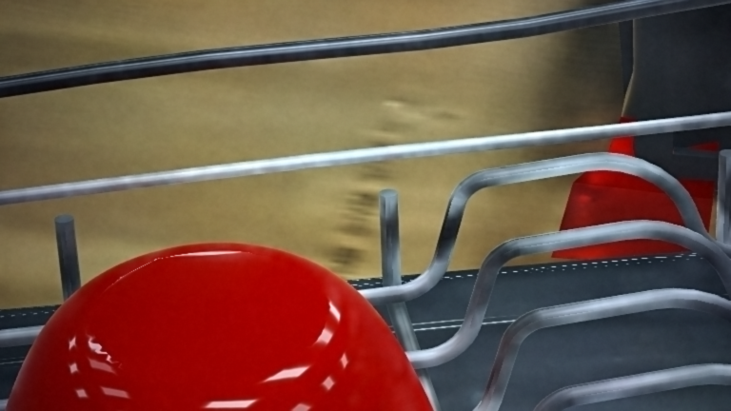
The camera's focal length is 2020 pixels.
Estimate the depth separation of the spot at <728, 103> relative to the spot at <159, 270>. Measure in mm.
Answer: 201 millimetres.
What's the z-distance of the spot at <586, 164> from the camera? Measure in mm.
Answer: 517 millimetres.
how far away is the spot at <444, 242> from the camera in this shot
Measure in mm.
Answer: 523 millimetres.
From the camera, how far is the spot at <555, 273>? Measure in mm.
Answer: 554 millimetres.
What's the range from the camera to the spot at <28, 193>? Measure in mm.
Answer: 515 millimetres.
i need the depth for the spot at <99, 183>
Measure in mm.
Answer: 517 millimetres.
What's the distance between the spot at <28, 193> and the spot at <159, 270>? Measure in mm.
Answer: 84 millimetres.
